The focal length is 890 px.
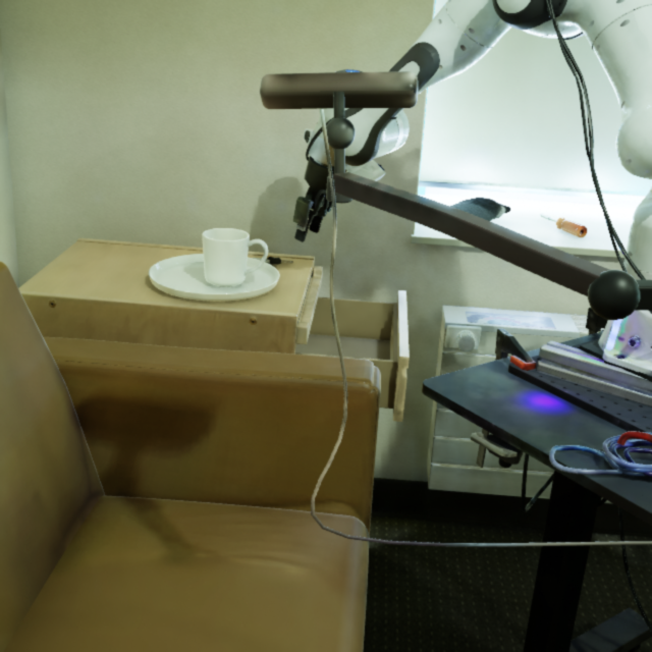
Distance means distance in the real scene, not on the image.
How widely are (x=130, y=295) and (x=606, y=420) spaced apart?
0.904 meters

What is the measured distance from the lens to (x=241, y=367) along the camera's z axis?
4.968 feet

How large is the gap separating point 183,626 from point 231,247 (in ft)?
2.443

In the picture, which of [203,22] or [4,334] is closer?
[4,334]

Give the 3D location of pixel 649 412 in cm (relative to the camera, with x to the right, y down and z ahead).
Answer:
(47.5, 12.7, 130.7)

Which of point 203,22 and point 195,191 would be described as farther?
point 195,191

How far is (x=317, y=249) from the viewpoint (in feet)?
6.923

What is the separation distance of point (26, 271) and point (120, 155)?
38.5 centimetres

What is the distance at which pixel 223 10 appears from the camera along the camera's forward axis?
6.352 ft

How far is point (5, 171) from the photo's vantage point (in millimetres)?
2064

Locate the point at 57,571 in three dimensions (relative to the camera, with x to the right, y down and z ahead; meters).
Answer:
(-0.410, 0.374, 1.356)

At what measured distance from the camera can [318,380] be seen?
1489 millimetres

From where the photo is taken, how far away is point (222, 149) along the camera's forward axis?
2.042 m

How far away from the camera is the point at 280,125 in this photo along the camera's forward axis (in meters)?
2.015

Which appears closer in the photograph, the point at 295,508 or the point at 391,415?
the point at 295,508

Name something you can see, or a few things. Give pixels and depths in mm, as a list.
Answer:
- white mug (218, 269): 1735 mm
- screwdriver (573, 229): 2140 mm
- white plate (192, 274): 1826 mm

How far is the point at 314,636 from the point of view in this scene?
1.243 m

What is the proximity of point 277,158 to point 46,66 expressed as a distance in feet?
1.829
